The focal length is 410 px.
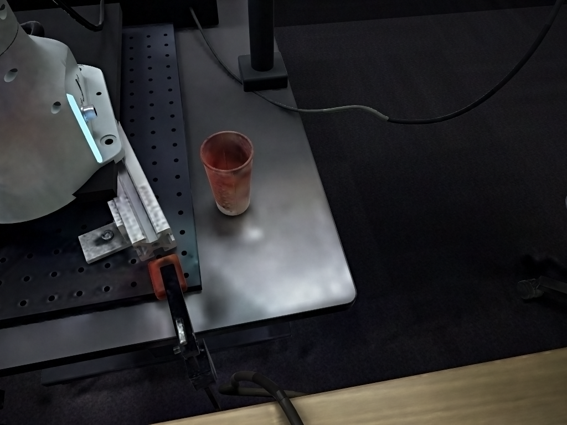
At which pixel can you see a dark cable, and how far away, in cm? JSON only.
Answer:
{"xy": [284, 402], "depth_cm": 30.2}

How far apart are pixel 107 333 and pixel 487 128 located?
5.297ft

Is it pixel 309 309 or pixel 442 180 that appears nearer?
pixel 309 309

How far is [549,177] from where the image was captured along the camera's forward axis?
1456 mm

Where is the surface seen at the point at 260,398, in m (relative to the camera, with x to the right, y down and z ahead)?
(-0.058, 0.470, 1.022)

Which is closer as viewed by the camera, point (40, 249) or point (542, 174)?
point (40, 249)

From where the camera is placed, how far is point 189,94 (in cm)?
56.8

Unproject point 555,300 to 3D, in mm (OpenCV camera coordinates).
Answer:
(799, 258, 1190)

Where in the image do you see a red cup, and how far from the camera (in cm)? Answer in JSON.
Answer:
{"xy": [232, 150], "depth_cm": 42.9}

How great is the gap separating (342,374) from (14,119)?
963 mm

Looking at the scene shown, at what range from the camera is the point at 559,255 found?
1275 millimetres

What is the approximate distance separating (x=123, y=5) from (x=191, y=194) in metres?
0.34

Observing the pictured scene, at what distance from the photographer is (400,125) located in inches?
62.70

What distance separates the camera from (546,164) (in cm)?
149.2

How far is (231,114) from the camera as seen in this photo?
1.805 feet

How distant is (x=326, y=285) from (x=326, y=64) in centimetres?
157.2

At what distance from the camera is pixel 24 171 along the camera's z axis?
34.9cm

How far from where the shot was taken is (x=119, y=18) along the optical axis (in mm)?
565
